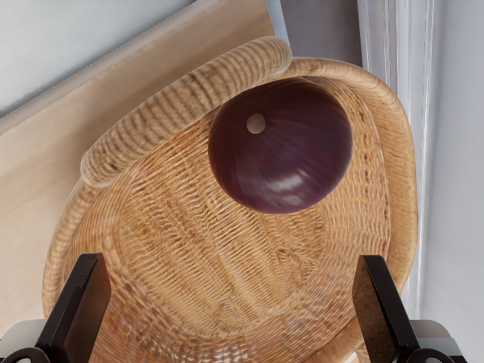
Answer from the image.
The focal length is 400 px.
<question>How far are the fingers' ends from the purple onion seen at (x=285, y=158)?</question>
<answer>0.075 meters</answer>
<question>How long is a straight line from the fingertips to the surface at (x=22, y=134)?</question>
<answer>0.145 meters</answer>
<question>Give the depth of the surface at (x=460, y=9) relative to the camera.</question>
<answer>0.394 meters</answer>
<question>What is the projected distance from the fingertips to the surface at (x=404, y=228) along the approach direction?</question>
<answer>0.157 meters</answer>
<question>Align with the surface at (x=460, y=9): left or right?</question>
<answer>right</answer>
